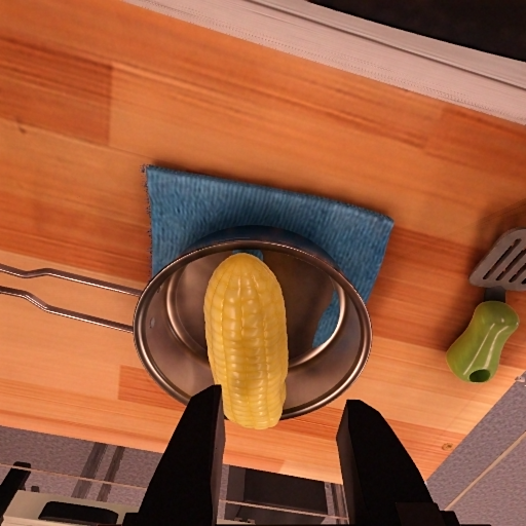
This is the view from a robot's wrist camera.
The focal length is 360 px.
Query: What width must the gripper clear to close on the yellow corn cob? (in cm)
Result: about 3.1 centimeters
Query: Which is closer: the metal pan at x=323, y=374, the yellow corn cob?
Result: the yellow corn cob
